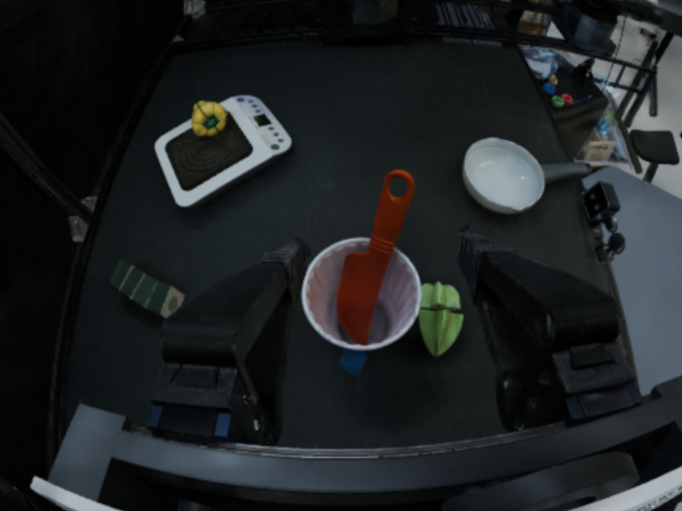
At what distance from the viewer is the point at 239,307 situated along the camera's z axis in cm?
8.8

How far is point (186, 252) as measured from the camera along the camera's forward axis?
1.492 ft

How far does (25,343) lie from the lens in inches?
13.39

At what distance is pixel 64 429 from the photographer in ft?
1.179

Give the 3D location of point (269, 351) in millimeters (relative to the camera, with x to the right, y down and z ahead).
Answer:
(-24, 32, 118)

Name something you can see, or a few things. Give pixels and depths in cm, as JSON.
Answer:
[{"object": "green block", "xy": [166, 297], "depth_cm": 39.1}, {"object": "green star fruit", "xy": [444, 322], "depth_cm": 35.1}, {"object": "knife", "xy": [351, 290], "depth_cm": 35.4}, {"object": "white toy induction cooker", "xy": [191, 182], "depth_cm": 45.8}, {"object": "toy frying pan", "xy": [494, 160], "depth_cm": 47.6}]

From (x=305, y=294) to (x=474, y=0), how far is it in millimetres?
808

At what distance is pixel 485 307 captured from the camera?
0.120 m

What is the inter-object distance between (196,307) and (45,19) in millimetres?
537

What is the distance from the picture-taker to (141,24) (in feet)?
1.771

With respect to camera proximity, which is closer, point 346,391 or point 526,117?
point 346,391

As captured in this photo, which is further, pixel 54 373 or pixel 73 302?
pixel 73 302

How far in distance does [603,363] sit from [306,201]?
16.98 inches

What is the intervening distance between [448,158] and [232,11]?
0.651 m

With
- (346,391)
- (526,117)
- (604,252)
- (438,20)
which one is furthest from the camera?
(438,20)

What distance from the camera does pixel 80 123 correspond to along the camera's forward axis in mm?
438

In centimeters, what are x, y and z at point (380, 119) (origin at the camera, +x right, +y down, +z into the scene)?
(5.8, -20.5, 52.5)

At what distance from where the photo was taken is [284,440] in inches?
14.04
